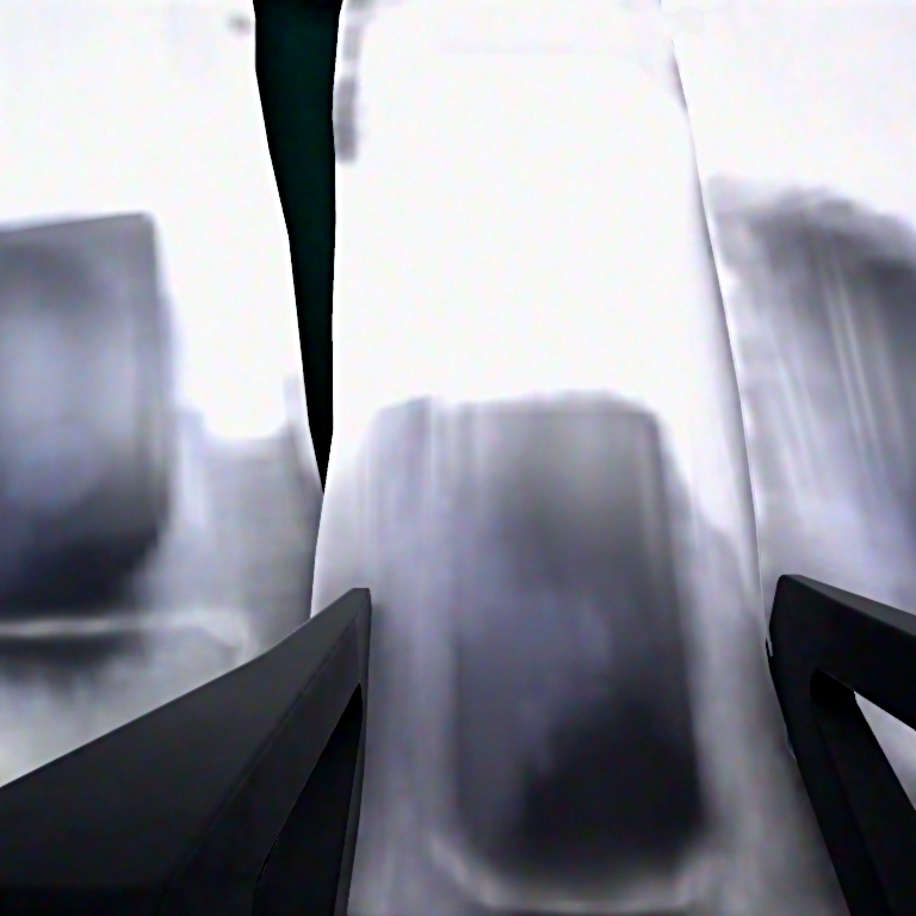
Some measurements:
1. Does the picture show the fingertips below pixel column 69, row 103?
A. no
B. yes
B. yes
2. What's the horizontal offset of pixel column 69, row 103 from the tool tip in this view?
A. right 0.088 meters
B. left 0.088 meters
B. left 0.088 meters
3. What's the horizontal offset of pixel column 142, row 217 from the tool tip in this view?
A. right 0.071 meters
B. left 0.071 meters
B. left 0.071 meters
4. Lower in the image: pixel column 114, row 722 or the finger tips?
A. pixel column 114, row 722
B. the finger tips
A. pixel column 114, row 722
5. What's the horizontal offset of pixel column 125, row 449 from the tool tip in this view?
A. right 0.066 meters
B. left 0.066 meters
B. left 0.066 meters
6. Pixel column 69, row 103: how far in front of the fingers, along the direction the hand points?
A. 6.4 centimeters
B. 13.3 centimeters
A. 6.4 centimeters
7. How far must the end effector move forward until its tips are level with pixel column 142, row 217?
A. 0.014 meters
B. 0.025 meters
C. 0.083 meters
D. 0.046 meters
D. 0.046 meters
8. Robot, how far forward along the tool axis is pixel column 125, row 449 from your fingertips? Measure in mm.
13 millimeters
